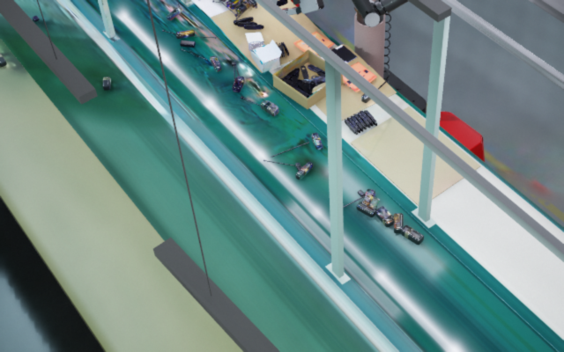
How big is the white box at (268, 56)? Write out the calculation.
Real size ≈ 15.0 cm
Edge pixels: (255, 63), (281, 51)
Apparent size = √((281 - 255)² + (63 - 51)²) = 29 px
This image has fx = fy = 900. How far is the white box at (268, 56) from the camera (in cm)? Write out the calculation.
Distance = focal length · real size / apparent size = 900 · 15.0 / 29 = 465.5 cm
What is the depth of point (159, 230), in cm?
390.9
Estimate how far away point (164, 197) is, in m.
4.029
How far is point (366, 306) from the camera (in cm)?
358.1
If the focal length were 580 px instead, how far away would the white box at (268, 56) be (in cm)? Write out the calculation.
Distance = focal length · real size / apparent size = 580 · 15.0 / 29 = 300.0 cm
